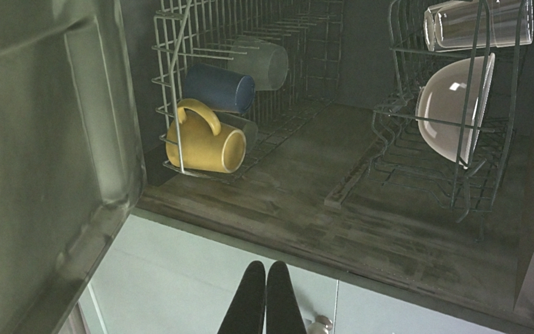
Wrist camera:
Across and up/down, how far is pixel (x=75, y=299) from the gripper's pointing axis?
Aligning the claw with pixel (x=75, y=299) in the end effector's frame takes 21.7 cm left and 26.8 cm down.
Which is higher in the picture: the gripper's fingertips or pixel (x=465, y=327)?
The gripper's fingertips are higher in the picture.
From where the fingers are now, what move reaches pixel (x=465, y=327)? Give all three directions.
You'd move 22.5 cm right, 29.5 cm down and 23.1 cm forward.
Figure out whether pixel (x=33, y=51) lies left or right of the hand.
left
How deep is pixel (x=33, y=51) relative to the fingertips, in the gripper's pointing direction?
Roughly 34.3 cm.
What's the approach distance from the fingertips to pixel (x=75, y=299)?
About 24.8 cm, forward only.
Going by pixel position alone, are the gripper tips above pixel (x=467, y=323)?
Yes.
